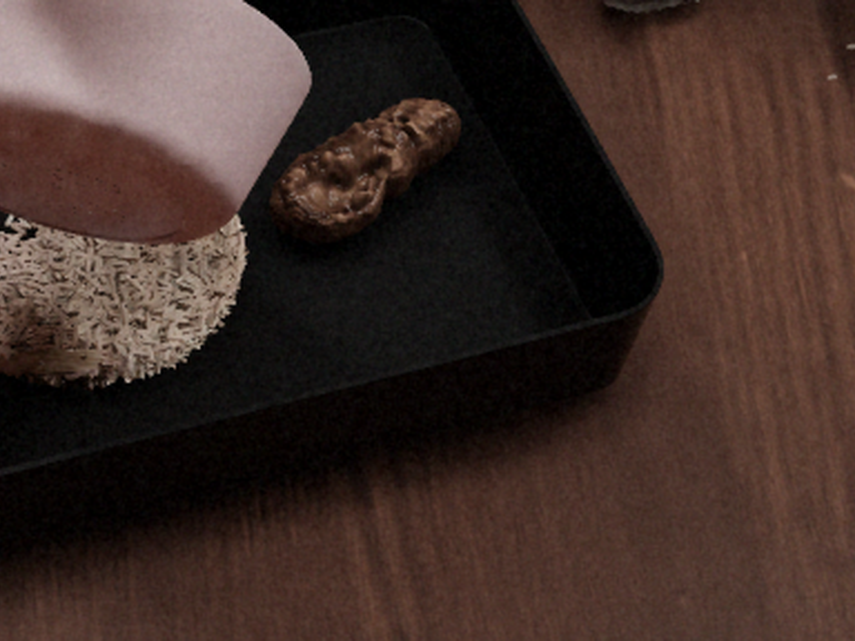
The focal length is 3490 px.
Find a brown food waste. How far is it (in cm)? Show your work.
Position in the image: (344, 192)
Edges: (345, 133), (384, 199)
Size in pixels = √((384 - 345)² + (199 - 133)²) = 77 px
Physical size ≈ 2.5 cm
Depth = focal length × physical size / size in pixels = 3490 × 2.5 / 77 = 113.3 cm
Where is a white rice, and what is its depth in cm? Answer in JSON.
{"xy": [165, 306], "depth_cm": 104.8}
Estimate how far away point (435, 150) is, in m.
1.100
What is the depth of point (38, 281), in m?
1.060
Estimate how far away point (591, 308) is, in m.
1.080
